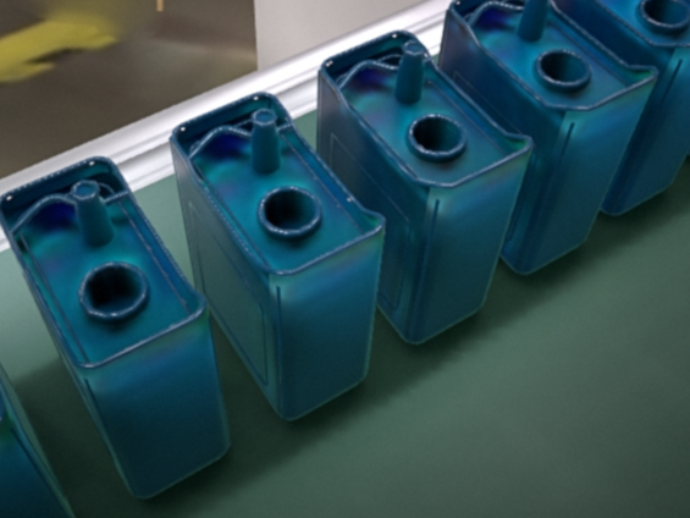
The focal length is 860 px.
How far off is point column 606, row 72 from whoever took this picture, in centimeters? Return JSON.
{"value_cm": 38.4}
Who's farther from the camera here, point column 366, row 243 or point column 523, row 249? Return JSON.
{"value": "point column 523, row 249"}
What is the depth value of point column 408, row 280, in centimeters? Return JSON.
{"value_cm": 38.1}
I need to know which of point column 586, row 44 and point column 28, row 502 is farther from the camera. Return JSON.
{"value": "point column 586, row 44"}
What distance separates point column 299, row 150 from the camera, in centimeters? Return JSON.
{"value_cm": 35.0}
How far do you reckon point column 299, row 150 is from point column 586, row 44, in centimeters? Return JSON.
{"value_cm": 14.6}
